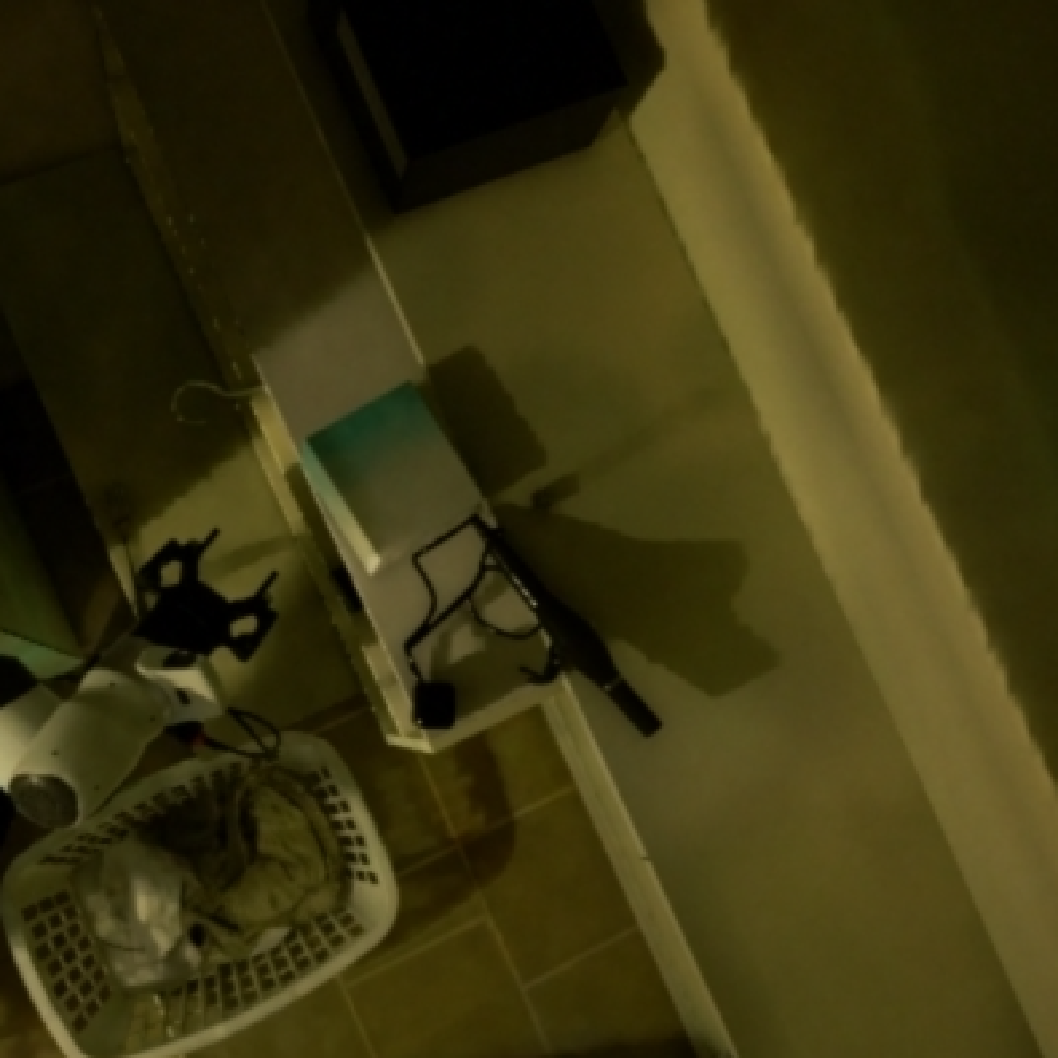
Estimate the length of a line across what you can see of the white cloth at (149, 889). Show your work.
Physical size ≈ 15.0 cm
Edges: (119, 920), (180, 859)
Size in the image = √((180 − 119)² + (920 − 859)²) = 86 px
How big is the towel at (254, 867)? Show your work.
Physical size ≈ 27.8 cm
Edges: (230, 794), (278, 940)
Size in the image = √((278 − 230)² + (940 − 794)²) = 154 px
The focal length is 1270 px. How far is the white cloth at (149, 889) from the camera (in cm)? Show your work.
Depth = focal length × physical size ÷ size in the image = 1270 × 15.0 ÷ 86 = 221.5 cm
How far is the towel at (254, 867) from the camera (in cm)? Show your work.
Depth = focal length × physical size ÷ size in the image = 1270 × 27.8 ÷ 154 = 229.3 cm
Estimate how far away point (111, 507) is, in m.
1.555
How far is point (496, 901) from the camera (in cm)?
241.2
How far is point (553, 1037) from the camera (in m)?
2.406
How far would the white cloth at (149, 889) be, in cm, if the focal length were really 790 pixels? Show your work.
Depth = focal length × physical size ÷ size in the image = 790 × 15.0 ÷ 86 = 137.8 cm
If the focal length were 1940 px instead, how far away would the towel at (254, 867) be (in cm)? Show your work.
Depth = focal length × physical size ÷ size in the image = 1940 × 27.8 ÷ 154 = 350.2 cm
